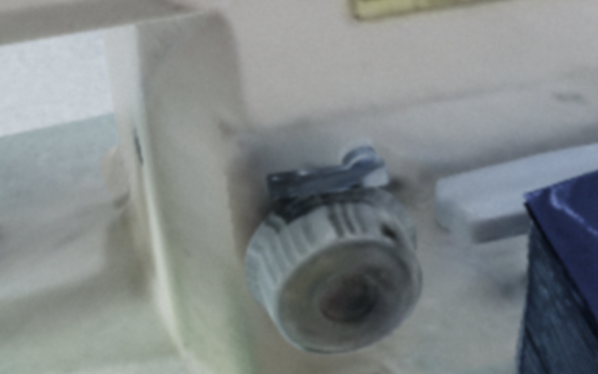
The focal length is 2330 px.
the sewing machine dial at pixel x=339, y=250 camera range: 0.56 metres
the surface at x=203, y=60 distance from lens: 0.56 metres
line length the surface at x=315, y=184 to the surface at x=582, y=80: 0.07 metres
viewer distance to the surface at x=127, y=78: 0.62 metres
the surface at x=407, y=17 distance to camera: 0.55 metres
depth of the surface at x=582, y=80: 0.57 metres
